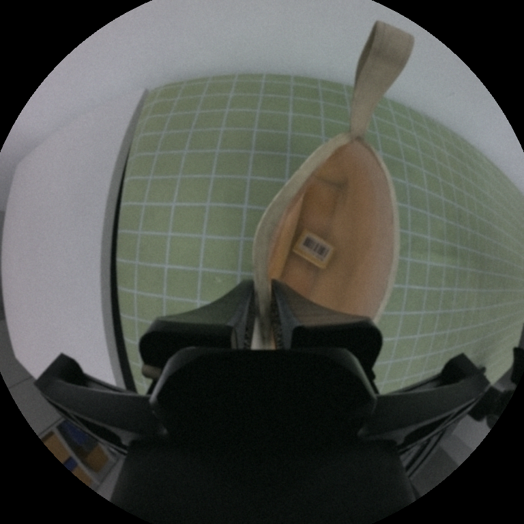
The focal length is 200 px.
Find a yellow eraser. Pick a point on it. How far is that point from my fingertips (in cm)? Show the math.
Where the fingertips would meet: pixel (262, 292), depth ≈ 11.0 cm
Yellow eraser: pixel (312, 250), depth ≈ 16.6 cm
Forward = object depth - fingertip depth = 16.6 - 11.0 = 5.6 cm
Right of the fingertips ≈ 4.4 cm
Down from the fingertips ≈ -2.8 cm
Distance = √(forward² + right² + down²) = √(5.6² + 4.4² + (-2.8)²) = 7.7 cm
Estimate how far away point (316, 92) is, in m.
0.229
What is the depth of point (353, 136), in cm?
9.5
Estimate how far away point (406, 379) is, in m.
0.230
